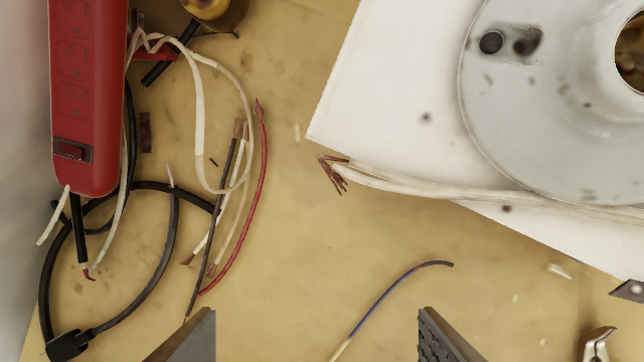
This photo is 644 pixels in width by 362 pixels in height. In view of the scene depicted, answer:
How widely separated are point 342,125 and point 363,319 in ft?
0.623

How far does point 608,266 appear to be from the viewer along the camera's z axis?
14.4 centimetres

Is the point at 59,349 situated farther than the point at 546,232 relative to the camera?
Yes

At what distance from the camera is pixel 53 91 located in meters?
0.257

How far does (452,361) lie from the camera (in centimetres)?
9.8

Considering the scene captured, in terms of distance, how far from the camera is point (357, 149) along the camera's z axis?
164 mm

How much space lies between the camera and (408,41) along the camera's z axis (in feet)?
0.508

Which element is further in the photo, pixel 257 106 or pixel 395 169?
pixel 257 106

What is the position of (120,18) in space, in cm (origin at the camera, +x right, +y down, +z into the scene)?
(-15.5, -12.5, 24.8)

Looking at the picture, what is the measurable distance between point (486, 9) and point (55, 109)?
312mm

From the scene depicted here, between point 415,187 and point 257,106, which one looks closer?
point 415,187

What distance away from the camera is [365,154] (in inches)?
6.44

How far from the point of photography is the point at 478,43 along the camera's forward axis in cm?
13.8

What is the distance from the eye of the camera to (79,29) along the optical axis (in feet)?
0.788

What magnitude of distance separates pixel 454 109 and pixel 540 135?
0.122 ft

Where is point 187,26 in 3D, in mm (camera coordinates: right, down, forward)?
(-120, -138, 290)

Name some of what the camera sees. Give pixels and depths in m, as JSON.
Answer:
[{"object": "short black cable", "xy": [149, 81], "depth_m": 0.305}, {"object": "long dark wire", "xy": [217, 199], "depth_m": 0.287}, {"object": "white looped cable", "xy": [199, 111], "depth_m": 0.235}, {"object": "thick black curved cable", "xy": [41, 309], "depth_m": 0.356}, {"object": "thin wire", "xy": [340, 349], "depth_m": 0.287}, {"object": "red power strip", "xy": [79, 121], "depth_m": 0.264}]

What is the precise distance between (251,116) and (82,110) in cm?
13.3
